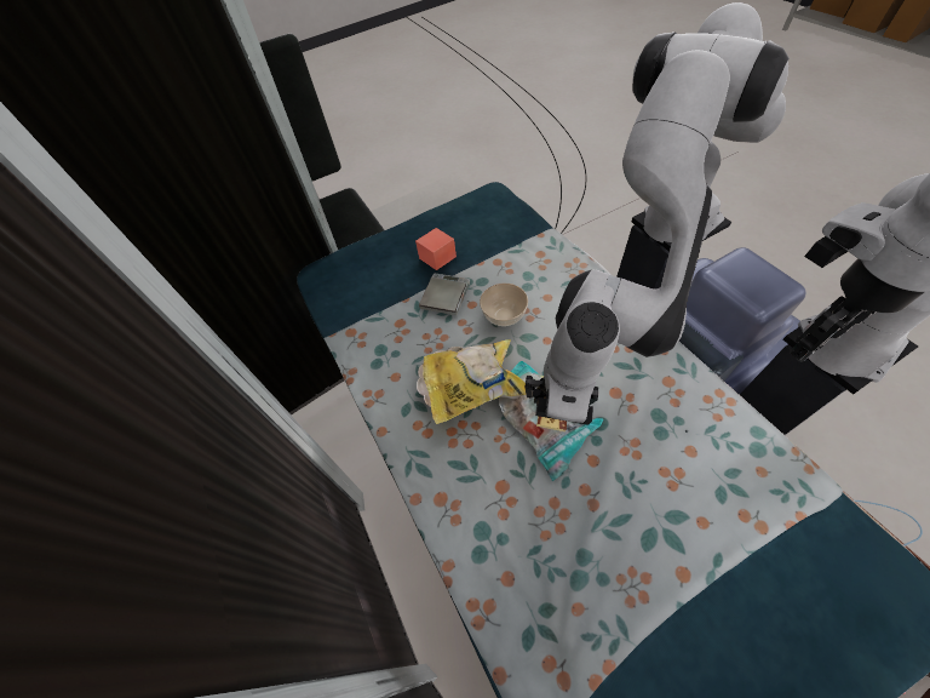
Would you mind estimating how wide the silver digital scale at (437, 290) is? ~4.1 inches
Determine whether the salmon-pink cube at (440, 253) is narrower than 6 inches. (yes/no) Yes
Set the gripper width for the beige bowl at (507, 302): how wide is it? ~4.7 inches
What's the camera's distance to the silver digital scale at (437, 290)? ~45.1 inches
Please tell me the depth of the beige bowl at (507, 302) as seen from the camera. ~43.9 inches
